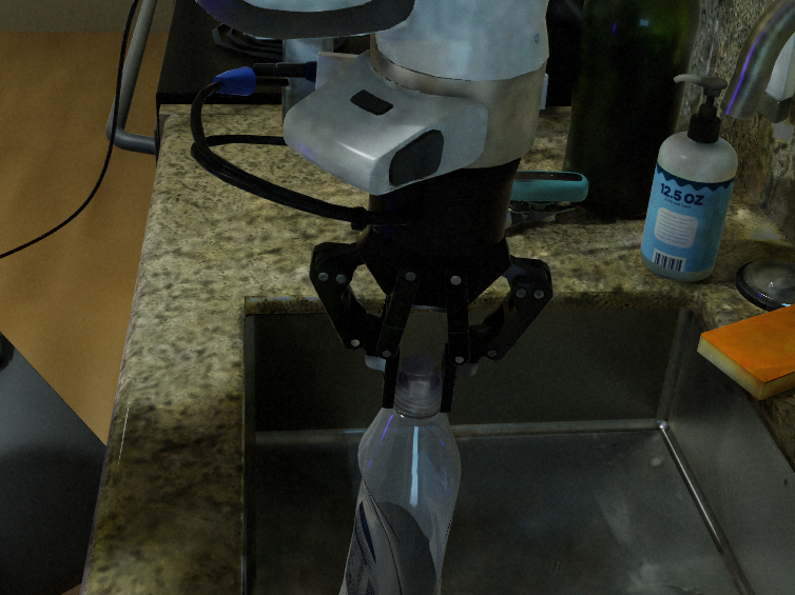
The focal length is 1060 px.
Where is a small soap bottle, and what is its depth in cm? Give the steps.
Pixel: (693, 248)
Edges: (673, 280), (701, 143)
Span in pixels = sqrt((701 - 673)**2 + (280 - 143)**2) = 140 px
Physical span ~ 12.7 cm
Distance from the camera = focal length * physical span / span in pixels = 1060 * 12.7 / 140 = 96.2 cm
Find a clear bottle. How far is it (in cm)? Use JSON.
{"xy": [415, 461], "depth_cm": 62.1}
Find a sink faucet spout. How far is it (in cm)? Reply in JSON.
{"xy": [779, 26], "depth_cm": 68.0}
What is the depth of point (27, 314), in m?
2.283
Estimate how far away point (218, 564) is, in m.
0.635
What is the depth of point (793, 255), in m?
1.001
